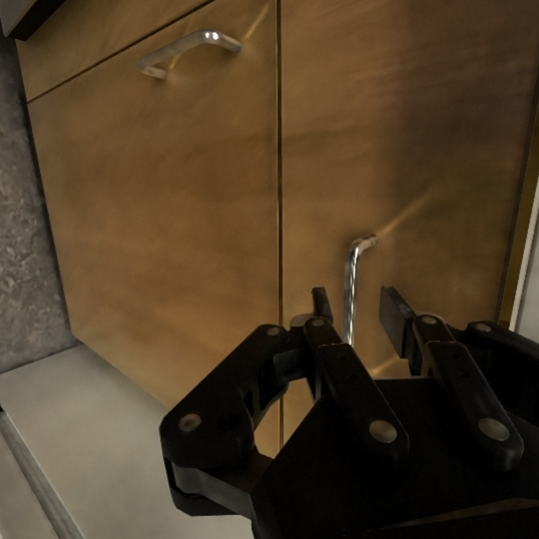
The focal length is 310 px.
**Is point [137, 218] sitting left or right of the fingertips? Return JSON.**
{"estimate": "left"}

**Should the hand be moved left or right to match up with point [139, 261]? Return JSON.**
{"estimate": "left"}

**Which way, and how far, should the hand shift sideways to be centered on point [320, 105] (metres)? Return JSON. Positive means right.**
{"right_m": -0.015}

